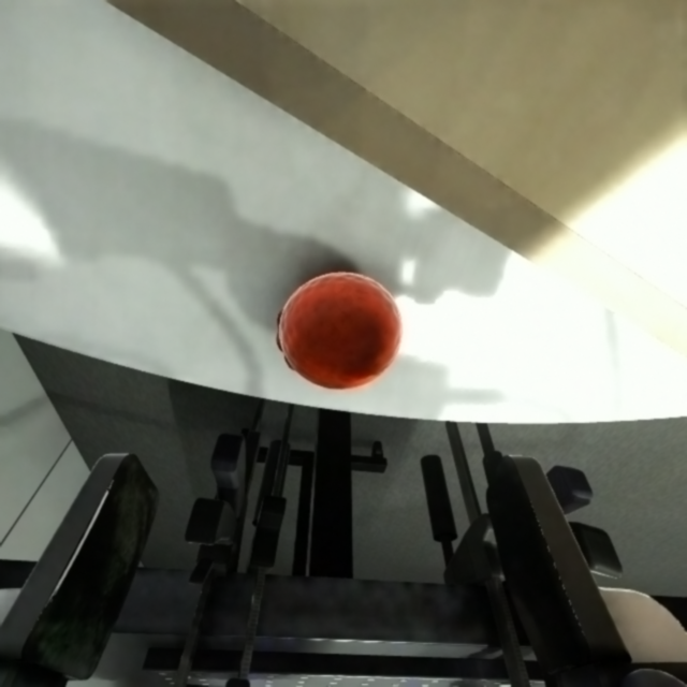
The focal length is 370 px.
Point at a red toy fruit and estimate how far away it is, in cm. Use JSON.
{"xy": [338, 351], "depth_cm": 11.1}
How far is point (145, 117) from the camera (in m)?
0.108
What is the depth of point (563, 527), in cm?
7.0
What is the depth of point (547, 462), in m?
1.557
